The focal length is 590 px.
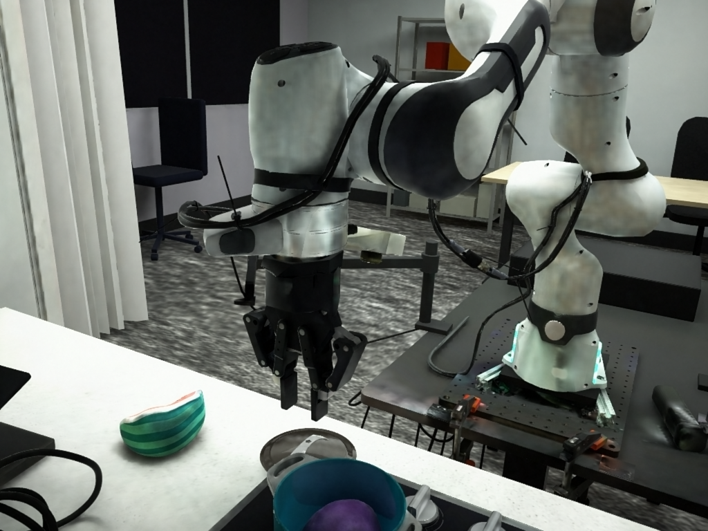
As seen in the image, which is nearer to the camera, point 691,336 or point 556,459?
point 556,459

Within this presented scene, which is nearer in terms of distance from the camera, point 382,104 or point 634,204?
point 382,104

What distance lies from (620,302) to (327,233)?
4.245 feet

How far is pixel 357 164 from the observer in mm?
546

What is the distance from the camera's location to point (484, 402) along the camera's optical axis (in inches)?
41.58

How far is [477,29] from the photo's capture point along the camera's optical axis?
0.61m

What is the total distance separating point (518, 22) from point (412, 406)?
693mm

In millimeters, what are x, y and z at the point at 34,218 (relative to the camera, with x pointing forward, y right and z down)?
(1170, -630, -92)

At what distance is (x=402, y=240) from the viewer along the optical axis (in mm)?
603

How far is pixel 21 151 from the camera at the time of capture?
3.689 ft

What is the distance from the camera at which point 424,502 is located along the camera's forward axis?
60.4cm

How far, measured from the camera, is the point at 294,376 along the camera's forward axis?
619 millimetres

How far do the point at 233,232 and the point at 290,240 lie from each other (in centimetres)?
4.9

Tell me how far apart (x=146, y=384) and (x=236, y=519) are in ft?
1.04

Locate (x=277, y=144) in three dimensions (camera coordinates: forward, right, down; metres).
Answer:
(0.486, -0.063, -0.099)

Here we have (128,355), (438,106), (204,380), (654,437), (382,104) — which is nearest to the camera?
(438,106)

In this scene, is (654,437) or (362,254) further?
(654,437)

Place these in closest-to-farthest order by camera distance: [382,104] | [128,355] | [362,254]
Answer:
[382,104]
[362,254]
[128,355]

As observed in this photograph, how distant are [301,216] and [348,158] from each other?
0.274 ft

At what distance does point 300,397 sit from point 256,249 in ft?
6.79

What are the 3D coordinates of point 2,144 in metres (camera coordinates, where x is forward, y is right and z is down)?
(1.087, -0.645, -0.221)

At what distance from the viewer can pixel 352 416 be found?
7.805 ft

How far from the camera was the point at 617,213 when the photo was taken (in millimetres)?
924
